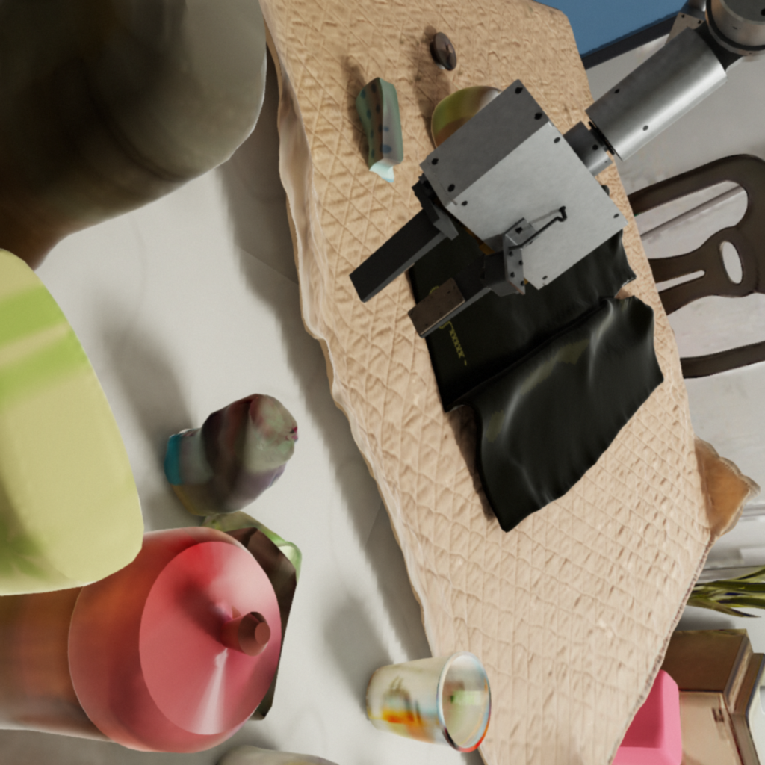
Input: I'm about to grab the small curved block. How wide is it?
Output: The breadth of the small curved block is about 35 millimeters.
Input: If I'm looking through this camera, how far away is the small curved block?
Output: In camera coordinates, the small curved block has a depth of 825 millimeters.
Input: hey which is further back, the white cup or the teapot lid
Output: Between the white cup and the teapot lid, the object deeper in the scene is the teapot lid.
